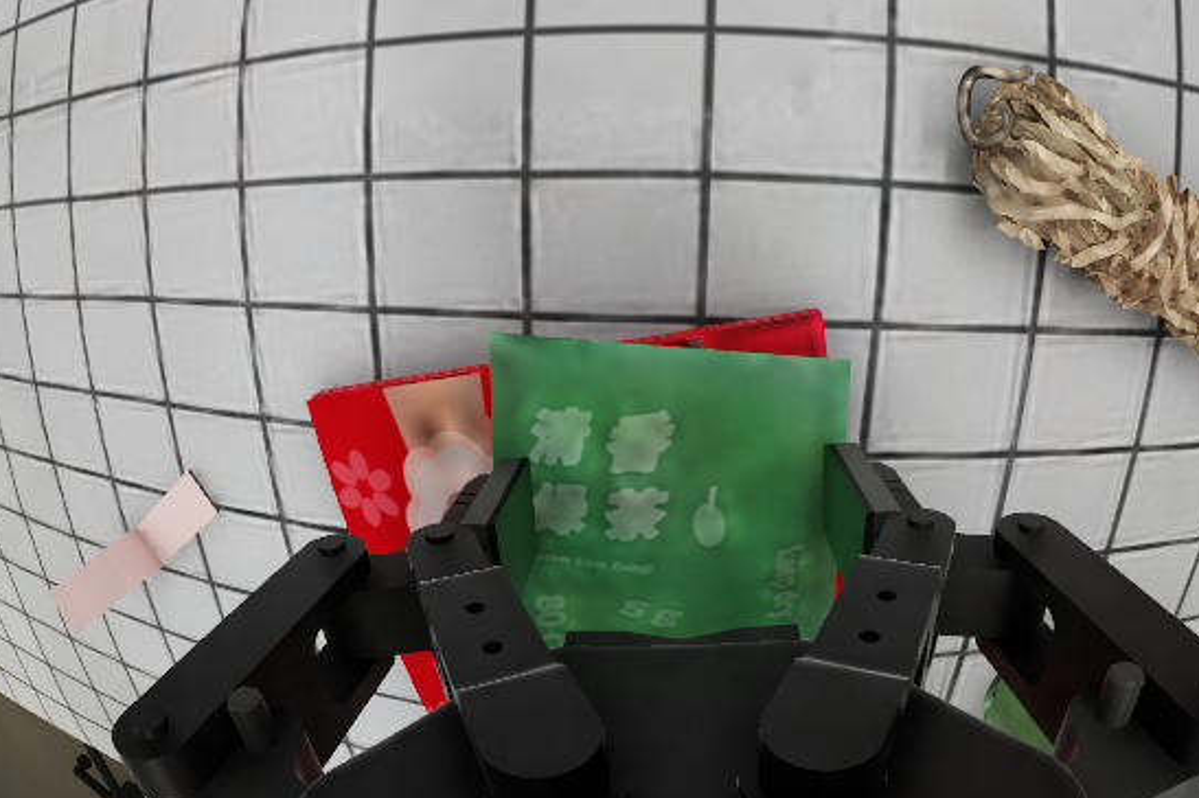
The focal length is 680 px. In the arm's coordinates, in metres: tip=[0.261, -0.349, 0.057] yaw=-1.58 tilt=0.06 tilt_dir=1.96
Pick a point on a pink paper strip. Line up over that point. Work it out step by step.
Pink paper strip: at (84, 595)
Spot straight below the gripper: (685, 446)
Gap right in the image: about -0.223 m
Gap up in the image: about -0.060 m
Image right, in the arm's axes = (cos(yaw), sin(yaw)) = (cos(-1.58), sin(-1.58)) = (-0.009, -1.000)
Image up, in the arm's axes = (-sin(yaw), cos(yaw)) = (1.000, -0.009)
Move = gap right * image right + gap up * image up = -0.223 * (-0.009, -1.000) + (-0.060) * (1.000, -0.009) = (-0.058, 0.224) m
Target = tip + move = (0.261, -0.349) + (-0.058, 0.224) = (0.203, -0.125) m
Distance to move = sqrt((-0.058)^2 + 0.224^2) = 0.231 m
Lined up to begin with (within 0.02 m)? 0.231 >= 0.02, so no
